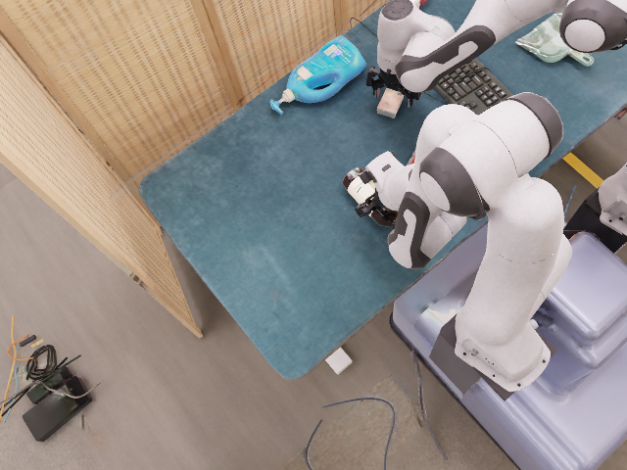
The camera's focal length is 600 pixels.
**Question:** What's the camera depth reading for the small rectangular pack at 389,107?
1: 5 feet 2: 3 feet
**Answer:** 1

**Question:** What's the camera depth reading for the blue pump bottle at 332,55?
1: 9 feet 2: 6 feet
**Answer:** 2

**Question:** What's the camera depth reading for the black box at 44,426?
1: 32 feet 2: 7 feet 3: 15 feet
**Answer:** 2

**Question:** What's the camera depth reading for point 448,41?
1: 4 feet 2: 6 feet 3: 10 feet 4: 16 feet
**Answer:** 1

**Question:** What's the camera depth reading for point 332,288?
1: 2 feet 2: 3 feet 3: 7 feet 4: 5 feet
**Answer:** 4

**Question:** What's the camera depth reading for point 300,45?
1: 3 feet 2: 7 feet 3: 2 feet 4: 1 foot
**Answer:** 2

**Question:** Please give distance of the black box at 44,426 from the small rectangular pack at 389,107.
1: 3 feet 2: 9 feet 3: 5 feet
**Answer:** 3

